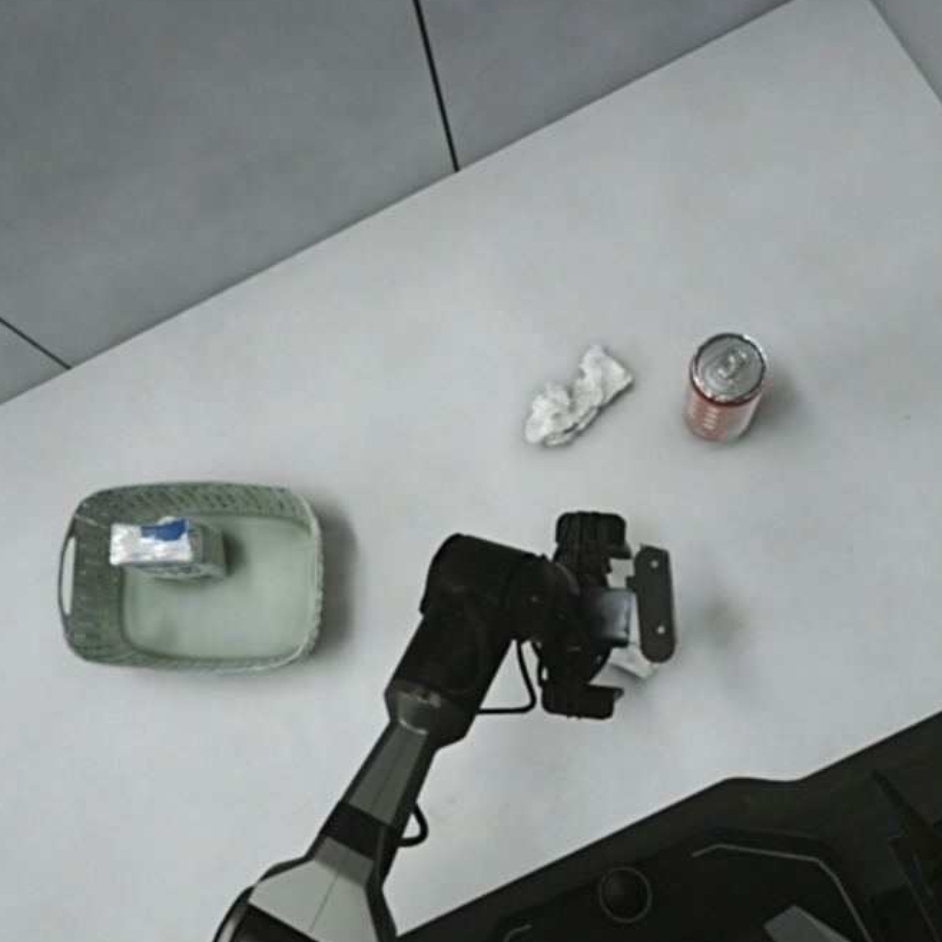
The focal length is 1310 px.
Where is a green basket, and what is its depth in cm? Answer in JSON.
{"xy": [265, 627], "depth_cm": 113.7}
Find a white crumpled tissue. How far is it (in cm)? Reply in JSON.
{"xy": [576, 413], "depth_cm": 111.7}
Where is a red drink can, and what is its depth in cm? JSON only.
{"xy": [733, 377], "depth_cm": 97.7}
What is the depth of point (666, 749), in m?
1.062
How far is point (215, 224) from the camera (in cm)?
109.8
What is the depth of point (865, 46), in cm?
117.2
